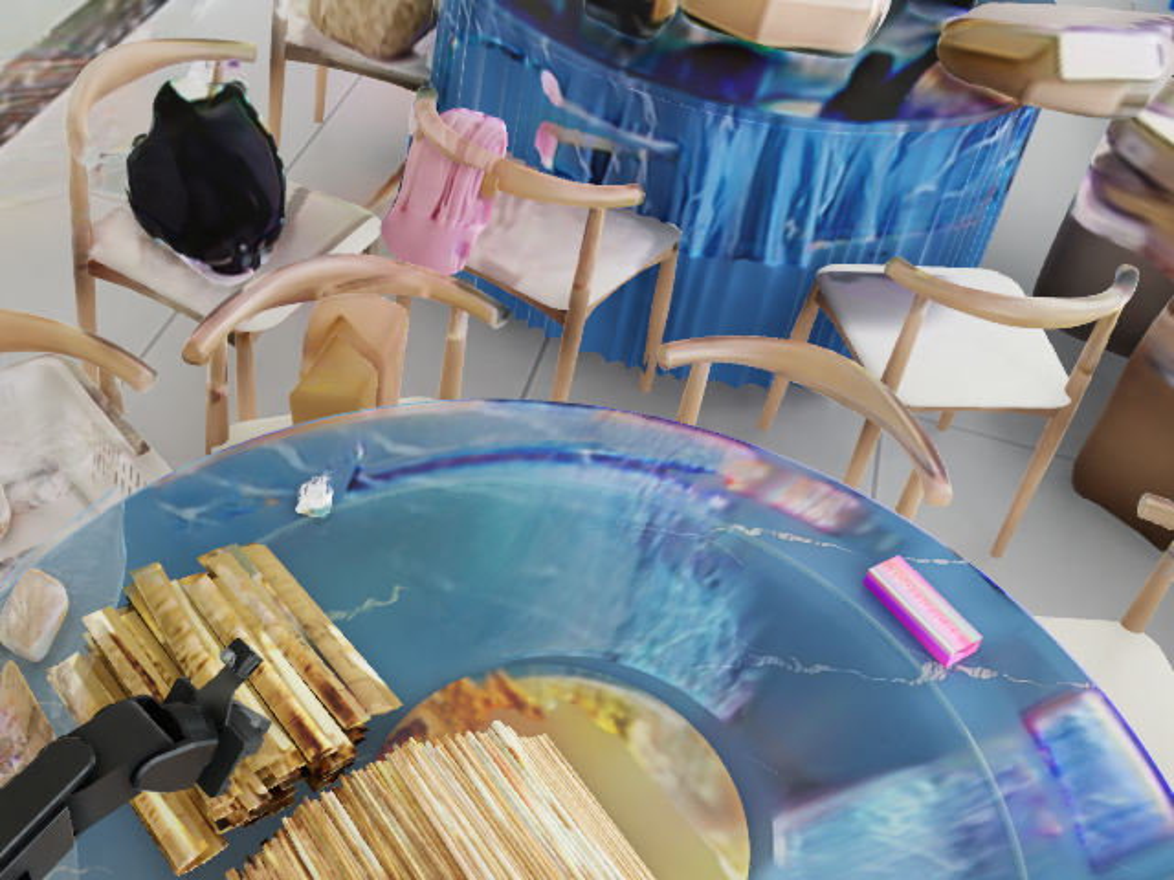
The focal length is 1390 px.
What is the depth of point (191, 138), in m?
2.515
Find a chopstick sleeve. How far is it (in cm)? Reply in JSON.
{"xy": [169, 611], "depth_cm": 146.2}
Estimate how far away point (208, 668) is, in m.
1.418
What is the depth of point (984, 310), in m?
2.402
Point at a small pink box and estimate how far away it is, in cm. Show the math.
Pixel: (919, 622)
Edge pixels: (877, 565), (967, 656)
Span in the image = √((967 - 877)² + (656 - 565)²) = 128 px
Physical span ≈ 15.7 cm
Distance from the camera = focal length × physical span / span in the image = 1390 × 15.7 / 128 = 170.5 cm
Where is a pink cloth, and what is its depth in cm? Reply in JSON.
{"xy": [450, 200], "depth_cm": 247.2}
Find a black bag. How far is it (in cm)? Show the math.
Pixel: (195, 164)
Edge pixels: (178, 255), (249, 98)
Span in the image = √((249 - 178)² + (255 - 98)²) = 172 px
Physical span ≈ 32.0 cm
Distance from the camera = focal length × physical span / span in the image = 1390 × 32.0 / 172 = 258.6 cm
